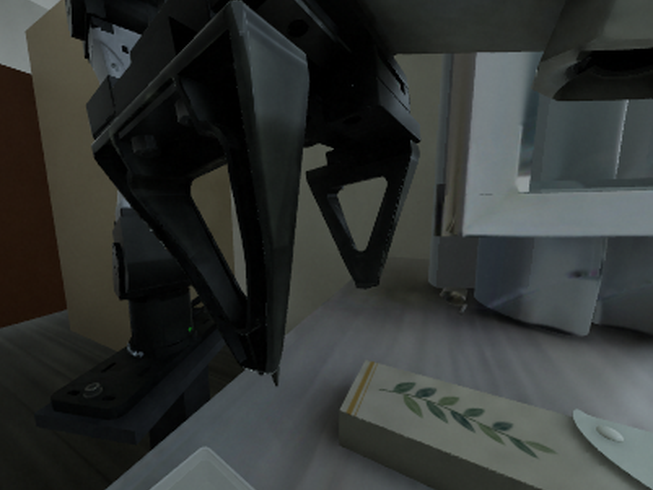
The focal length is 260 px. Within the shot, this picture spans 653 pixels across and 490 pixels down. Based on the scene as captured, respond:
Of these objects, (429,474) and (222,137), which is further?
(429,474)

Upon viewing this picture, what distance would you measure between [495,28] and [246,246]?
0.297 feet

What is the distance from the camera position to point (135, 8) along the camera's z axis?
0.243 metres

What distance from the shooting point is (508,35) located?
80mm

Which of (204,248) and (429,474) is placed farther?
(429,474)

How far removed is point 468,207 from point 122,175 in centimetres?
31.2

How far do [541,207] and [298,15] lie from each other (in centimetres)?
32.4

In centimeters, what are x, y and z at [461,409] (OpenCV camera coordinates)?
(9.1, 11.6, 19.5)

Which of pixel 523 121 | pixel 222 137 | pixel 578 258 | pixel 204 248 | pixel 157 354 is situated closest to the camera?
pixel 222 137

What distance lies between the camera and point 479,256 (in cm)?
49.1

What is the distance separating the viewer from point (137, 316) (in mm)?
241

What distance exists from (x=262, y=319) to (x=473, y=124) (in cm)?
31.2

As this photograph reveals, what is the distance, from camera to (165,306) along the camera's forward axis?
248 millimetres

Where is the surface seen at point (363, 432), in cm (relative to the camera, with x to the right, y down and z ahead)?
(2.2, 12.8, 18.0)

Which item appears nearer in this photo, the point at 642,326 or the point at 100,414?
the point at 100,414

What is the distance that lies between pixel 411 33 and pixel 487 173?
0.246m

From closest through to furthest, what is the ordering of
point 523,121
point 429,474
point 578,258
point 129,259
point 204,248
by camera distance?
1. point 204,248
2. point 429,474
3. point 129,259
4. point 523,121
5. point 578,258

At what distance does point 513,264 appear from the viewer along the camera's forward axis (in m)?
0.422

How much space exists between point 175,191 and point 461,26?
0.319 ft

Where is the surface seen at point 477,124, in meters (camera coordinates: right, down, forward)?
(0.150, -0.124, 0.289)

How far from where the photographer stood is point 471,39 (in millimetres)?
87

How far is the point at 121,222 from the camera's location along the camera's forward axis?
0.204m

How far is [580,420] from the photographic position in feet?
0.616
